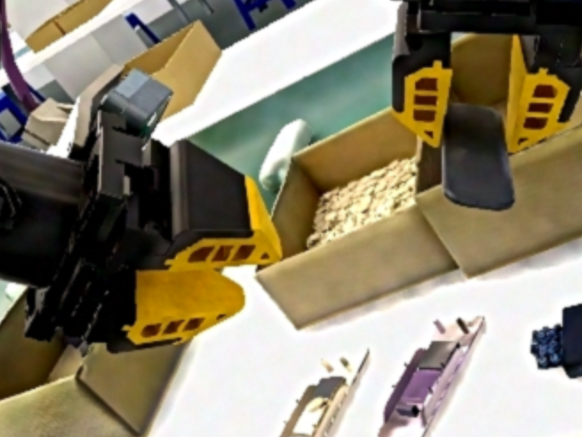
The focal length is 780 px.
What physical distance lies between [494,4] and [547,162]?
0.154 m

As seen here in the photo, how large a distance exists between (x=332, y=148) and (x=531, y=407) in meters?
0.326

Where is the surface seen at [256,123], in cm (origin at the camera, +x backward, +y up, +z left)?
(-101.2, 12.2, 4.4)

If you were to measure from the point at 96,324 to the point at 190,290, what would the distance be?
5.0 centimetres

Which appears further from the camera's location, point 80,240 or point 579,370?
point 579,370

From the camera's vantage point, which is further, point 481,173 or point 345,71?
point 345,71

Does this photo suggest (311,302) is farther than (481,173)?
Yes

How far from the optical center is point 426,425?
16.68 inches

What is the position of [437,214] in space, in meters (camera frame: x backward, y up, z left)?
(-0.479, 0.003, -0.090)

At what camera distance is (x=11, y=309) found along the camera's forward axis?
0.738 meters

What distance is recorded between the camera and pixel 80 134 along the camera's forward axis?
1.169 ft

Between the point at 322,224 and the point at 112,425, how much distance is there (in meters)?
0.220

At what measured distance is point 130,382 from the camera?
0.588 metres

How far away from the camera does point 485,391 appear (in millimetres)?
422

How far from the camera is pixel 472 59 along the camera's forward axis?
0.640 meters

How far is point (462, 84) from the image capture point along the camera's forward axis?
0.656 m

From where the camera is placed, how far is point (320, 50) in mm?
1087
